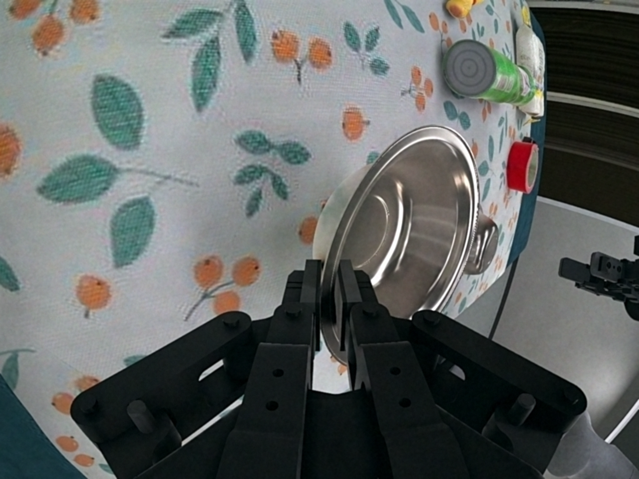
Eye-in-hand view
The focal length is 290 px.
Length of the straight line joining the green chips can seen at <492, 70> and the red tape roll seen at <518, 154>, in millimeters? 297 mm or so.
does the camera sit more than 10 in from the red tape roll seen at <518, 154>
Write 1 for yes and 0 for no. 1
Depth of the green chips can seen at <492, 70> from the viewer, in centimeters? 22.4 cm from the camera.
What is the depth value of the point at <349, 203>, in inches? 3.8 in from the camera.
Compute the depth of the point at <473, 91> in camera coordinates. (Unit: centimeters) 25.4 cm.
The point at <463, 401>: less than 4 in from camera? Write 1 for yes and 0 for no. 1
